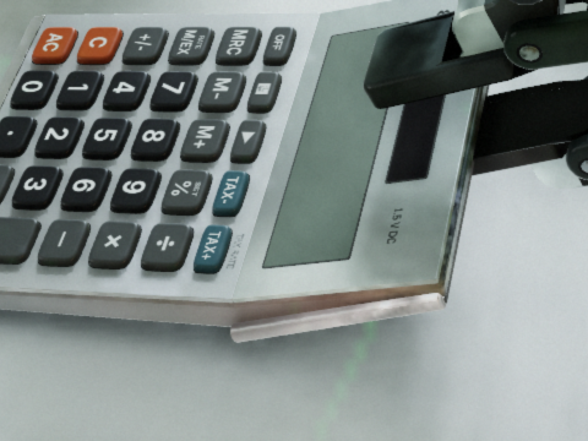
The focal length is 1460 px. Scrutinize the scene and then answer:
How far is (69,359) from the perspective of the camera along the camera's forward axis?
0.369 meters

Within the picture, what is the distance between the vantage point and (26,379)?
0.366 meters

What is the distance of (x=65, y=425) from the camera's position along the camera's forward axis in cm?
35.7

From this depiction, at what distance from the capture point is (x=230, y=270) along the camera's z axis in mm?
352

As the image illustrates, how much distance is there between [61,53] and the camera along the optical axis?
0.416 m

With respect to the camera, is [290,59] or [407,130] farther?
[290,59]

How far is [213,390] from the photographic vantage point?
0.362 metres

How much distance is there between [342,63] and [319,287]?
0.078 m

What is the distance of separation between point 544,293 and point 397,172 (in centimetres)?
5.7

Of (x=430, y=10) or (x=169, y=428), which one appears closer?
(x=169, y=428)

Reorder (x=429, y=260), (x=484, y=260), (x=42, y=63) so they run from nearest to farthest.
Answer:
(x=429, y=260) < (x=484, y=260) < (x=42, y=63)

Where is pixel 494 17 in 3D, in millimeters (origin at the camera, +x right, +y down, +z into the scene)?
(44, -45, 321)

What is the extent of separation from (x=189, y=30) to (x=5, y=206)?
74 millimetres

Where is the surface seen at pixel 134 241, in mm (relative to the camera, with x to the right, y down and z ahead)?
(-40, 5, 363)

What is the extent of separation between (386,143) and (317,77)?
39 millimetres

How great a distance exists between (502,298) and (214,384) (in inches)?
3.05

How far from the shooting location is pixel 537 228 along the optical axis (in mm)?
391

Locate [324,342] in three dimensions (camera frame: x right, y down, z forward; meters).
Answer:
(0.008, 0.031, 0.370)

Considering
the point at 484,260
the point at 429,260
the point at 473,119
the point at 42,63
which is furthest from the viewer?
the point at 42,63

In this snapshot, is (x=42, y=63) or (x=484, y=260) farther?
(x=42, y=63)

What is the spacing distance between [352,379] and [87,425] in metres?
0.066

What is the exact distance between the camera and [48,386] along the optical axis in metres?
0.364

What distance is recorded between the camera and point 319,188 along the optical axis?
35.9 centimetres
